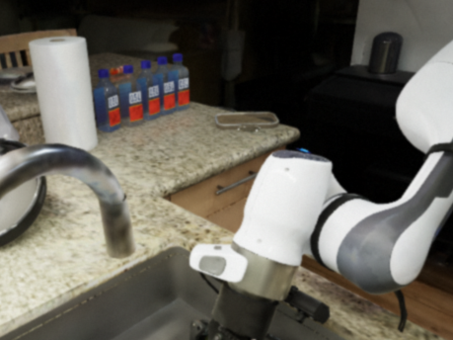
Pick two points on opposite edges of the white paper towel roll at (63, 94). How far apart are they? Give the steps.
True size ≈ 14.0 cm
Edge pixels: (37, 98), (91, 91)
Size in pixels = √((91 - 37)² + (98 - 91)²) = 54 px
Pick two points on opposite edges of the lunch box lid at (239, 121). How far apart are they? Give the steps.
True size ≈ 19.0 cm
Edge pixels: (215, 121), (279, 121)
Size in pixels = 279 - 215 = 64 px
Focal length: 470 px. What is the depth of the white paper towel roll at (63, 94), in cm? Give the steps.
Distance = focal length · true size / size in pixels = 470 · 14.0 / 54 = 121.9 cm
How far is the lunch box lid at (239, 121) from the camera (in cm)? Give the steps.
Distance = focal length · true size / size in pixels = 470 · 19.0 / 64 = 139.5 cm
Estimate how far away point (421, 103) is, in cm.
60.4
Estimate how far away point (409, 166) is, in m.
1.974
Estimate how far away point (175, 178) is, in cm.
110.6
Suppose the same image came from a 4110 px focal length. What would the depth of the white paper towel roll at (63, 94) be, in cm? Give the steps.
Distance = focal length · true size / size in pixels = 4110 · 14.0 / 54 = 1065.6 cm
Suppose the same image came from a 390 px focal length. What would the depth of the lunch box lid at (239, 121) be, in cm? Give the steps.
Distance = focal length · true size / size in pixels = 390 · 19.0 / 64 = 115.8 cm
